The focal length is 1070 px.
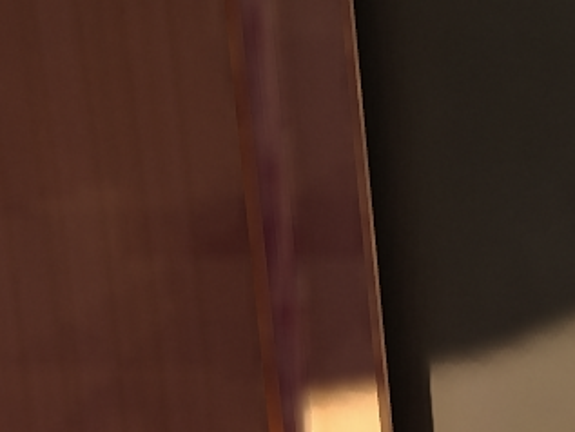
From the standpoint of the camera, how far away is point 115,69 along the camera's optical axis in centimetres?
14.0

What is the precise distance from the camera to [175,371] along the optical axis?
0.14m

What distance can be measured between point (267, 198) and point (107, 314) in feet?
0.09

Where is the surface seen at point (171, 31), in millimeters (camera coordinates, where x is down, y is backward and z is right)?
(-24, -139, -15)

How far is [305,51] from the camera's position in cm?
13.6

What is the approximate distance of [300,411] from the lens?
141mm

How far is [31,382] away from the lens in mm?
145

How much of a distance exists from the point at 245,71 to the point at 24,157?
0.105 feet

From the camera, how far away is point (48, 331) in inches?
5.67

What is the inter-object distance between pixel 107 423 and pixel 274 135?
0.04 meters

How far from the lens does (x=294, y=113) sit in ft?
0.45

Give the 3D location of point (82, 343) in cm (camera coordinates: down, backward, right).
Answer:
(1.7, -14.3, -2.8)

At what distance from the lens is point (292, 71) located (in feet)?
0.45

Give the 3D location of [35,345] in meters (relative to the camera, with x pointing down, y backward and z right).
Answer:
(0.018, -0.144, -0.035)

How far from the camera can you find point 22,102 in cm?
14.3

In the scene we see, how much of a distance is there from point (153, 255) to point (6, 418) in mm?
32

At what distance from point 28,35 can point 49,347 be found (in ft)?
0.14
